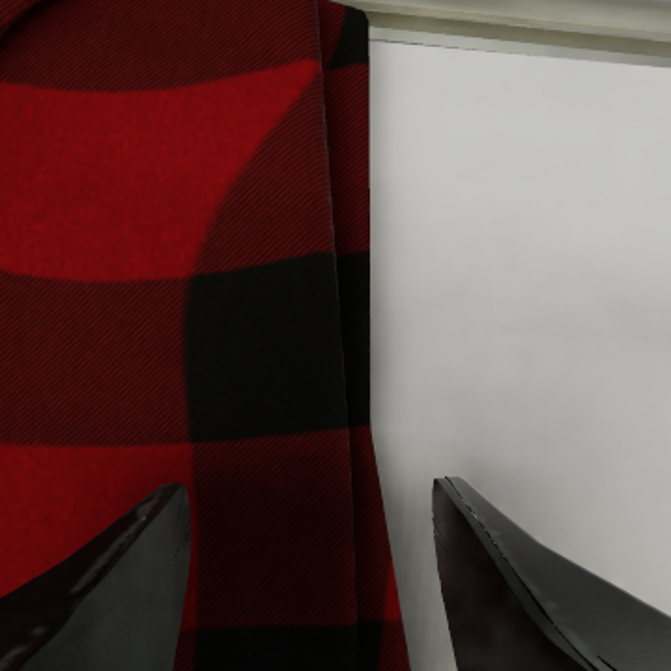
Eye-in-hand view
the spot at pixel <83, 256> side relative to gripper (left/right):
left
the spot at pixel <228, 455> left or right of hand:
left
the spot at pixel <83, 256> approach depth from the fingertips:
0.050 m
finger-to-spot at pixel <617, 313> gap:
0.087 m
